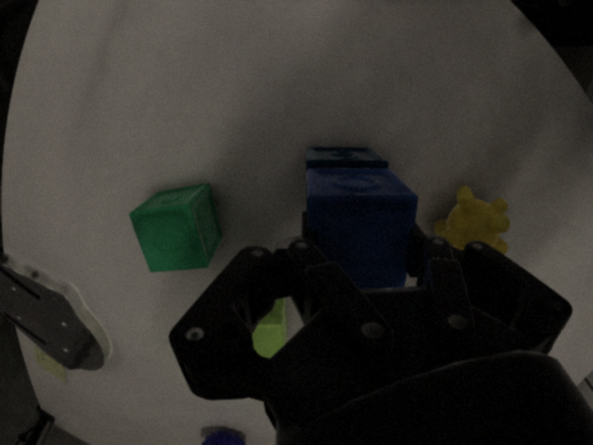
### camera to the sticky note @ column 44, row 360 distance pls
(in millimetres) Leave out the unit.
389

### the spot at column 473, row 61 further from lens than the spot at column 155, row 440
No.

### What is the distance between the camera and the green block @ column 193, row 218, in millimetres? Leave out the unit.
208

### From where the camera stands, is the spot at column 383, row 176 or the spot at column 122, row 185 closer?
spot at column 383, row 176

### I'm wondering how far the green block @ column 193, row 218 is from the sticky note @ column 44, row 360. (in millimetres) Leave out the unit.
514

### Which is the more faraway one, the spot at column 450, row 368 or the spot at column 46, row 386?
spot at column 46, row 386

